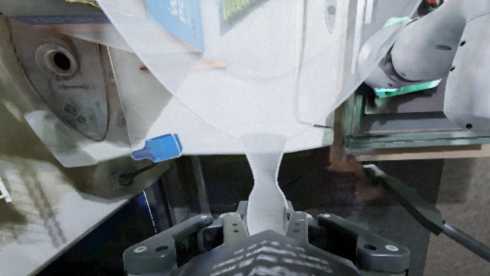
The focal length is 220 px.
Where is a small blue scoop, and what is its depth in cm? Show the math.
Pixel: (172, 142)
Edges: (133, 157), (180, 142)
Size in pixels = sqrt((180 - 133)^2 + (157 - 142)^2) = 49 px
True size: about 12.7 cm
Depth = focal length * true size / size in pixels = 220 * 12.7 / 49 = 57.0 cm
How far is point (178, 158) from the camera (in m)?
1.531
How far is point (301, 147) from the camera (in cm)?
59.6
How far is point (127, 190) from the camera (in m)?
1.052
